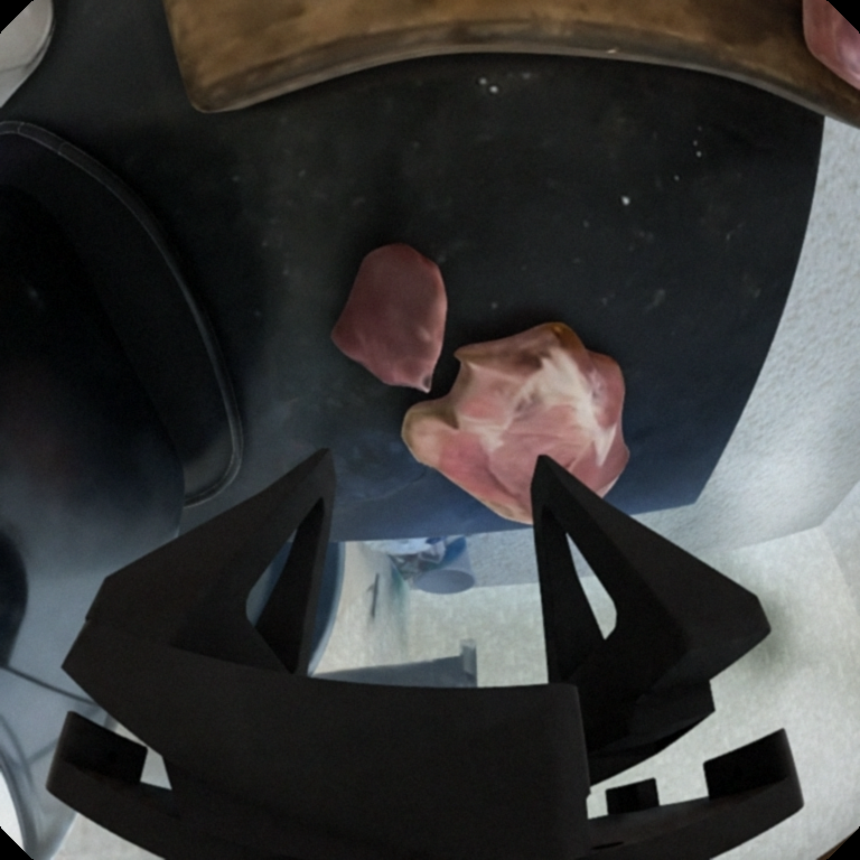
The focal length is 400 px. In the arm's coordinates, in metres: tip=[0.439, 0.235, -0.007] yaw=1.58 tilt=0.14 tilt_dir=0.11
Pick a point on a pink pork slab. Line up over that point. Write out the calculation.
Pink pork slab: pixel (494, 452)
Where the gripper would land: (434, 355)
Offset right in the picture ≈ 0.031 m
Offset up in the picture ≈ -0.055 m
Picture right, in the arm's axes = (cos(yaw), sin(yaw)) = (cos(1.58), sin(1.58)) = (-0.009, 1.000)
Picture up, in the arm's axes = (-sin(yaw), cos(yaw)) = (-1.000, -0.009)
Move = offset right × picture right + offset up × picture up = 0.031 × (-0.009, 1.000) + (-0.055) × (-1.000, -0.009) = (0.055, 0.031) m
Target = tip + move = (0.439, 0.235) + (0.055, 0.031) = (0.494, 0.266) m
Distance to move = √(0.055² + 0.031²) = 0.063 m
Lined up before moving (within 0.02 m)? 0.063 ≥ 0.02, so no
